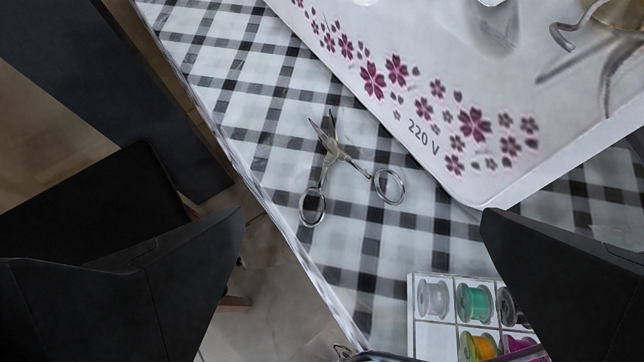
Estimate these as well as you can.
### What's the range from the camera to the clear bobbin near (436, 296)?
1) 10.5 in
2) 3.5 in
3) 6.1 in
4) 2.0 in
3) 6.1 in

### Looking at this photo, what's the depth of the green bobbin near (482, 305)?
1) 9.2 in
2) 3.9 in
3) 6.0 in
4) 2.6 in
3) 6.0 in

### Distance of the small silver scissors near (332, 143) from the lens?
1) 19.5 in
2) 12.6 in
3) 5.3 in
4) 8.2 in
4) 8.2 in

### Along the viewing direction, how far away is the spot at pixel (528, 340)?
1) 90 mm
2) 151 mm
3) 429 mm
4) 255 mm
2) 151 mm

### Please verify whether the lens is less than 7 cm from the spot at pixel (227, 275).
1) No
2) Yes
1) No

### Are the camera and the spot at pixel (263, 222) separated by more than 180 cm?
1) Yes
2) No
2) No

